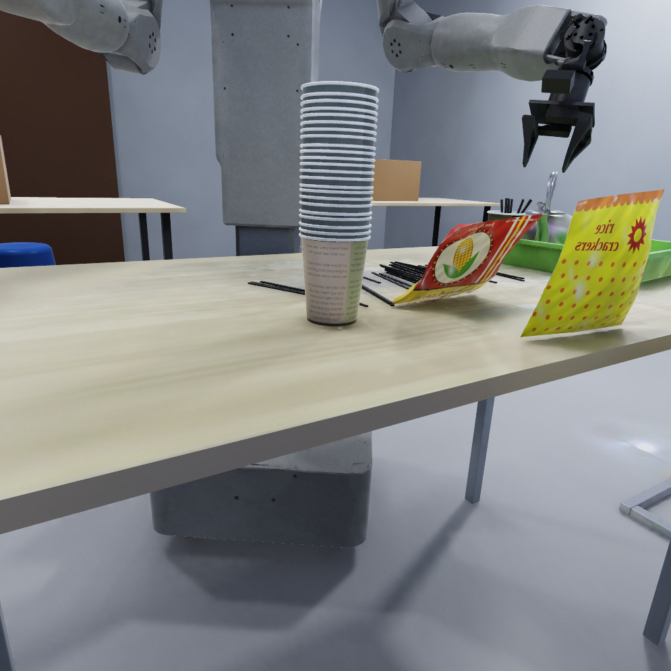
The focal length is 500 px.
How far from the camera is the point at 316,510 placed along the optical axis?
1081mm

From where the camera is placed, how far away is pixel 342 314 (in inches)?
19.96

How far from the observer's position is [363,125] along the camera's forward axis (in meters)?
0.452

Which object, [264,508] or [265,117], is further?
[264,508]

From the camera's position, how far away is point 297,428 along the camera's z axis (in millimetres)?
309

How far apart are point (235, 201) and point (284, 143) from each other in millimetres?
148

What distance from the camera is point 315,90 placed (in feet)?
1.451

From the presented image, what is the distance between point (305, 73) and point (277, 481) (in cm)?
80.7

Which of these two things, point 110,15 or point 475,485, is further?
point 475,485

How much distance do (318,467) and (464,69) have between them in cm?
88.3

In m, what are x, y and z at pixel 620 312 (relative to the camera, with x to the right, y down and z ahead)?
(0.291, -0.023, 0.510)

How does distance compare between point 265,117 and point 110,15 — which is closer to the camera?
point 110,15

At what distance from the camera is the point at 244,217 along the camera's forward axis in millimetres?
1007

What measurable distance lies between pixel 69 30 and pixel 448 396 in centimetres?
80.1

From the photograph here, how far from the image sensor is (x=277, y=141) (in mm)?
960

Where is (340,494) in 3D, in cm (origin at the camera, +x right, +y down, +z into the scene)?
(1.0, 33.9, 106.5)

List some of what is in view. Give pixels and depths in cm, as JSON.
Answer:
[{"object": "metal stand", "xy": [651, 521], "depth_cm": 128.0}, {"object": "yellow snack bag", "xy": [619, 243], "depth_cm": 46.3}, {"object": "red snack bag", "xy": [462, 257], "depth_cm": 57.2}]

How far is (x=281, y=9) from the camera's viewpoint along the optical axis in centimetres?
89.2
